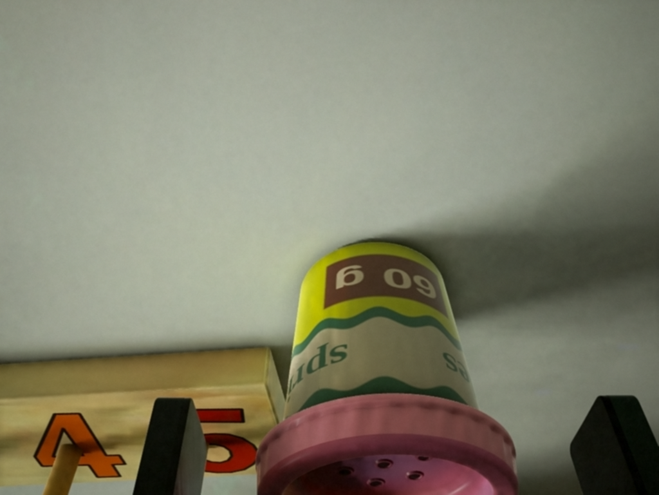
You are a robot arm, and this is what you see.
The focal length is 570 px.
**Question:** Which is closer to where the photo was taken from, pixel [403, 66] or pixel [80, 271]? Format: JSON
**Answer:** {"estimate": "pixel [403, 66]"}

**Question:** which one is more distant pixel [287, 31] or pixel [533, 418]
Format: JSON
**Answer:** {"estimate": "pixel [533, 418]"}

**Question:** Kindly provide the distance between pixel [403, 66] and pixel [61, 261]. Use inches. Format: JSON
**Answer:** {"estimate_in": 3.8}

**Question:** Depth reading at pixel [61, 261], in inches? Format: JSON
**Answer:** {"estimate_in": 5.6}

